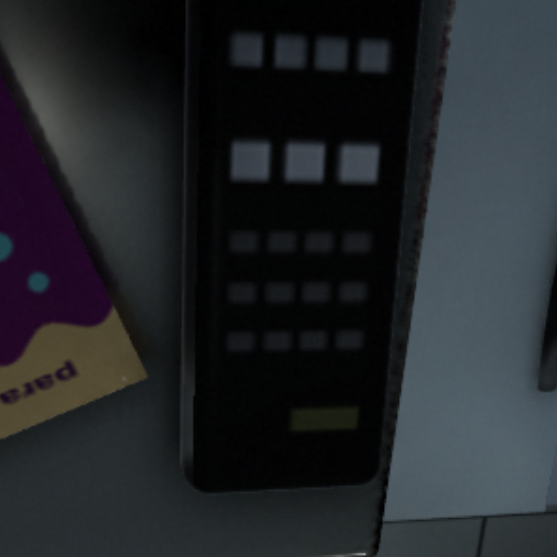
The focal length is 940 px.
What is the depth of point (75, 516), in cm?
21.8
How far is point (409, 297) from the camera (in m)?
0.217
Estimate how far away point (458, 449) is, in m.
0.375
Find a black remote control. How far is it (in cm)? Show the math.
Pixel: (291, 323)
Endpoints: (184, 179), (406, 182)
Apparent size = √((406 - 184)² + (182 - 179)²) = 222 px
True size ≈ 4.4 cm
Depth = focal length × true size / apparent size = 940 × 4.4 / 222 = 18.6 cm
